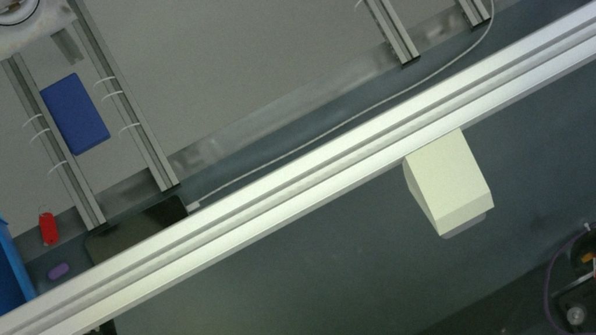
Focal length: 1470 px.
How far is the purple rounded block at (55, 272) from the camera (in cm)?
217.3
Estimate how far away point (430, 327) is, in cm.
214.9
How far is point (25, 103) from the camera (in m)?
2.170
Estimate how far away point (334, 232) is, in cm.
217.1
